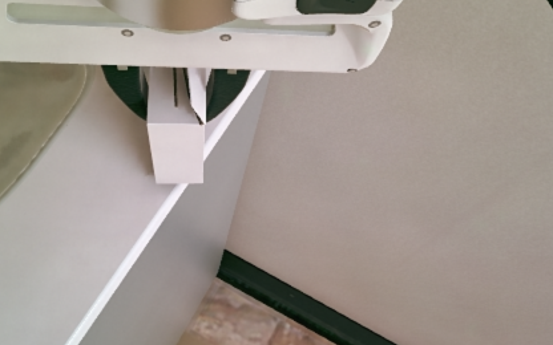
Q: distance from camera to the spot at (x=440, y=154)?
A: 55.5 centimeters
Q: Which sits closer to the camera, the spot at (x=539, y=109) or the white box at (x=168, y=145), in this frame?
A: The white box at (x=168, y=145)
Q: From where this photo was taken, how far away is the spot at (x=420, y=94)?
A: 49.9 centimeters
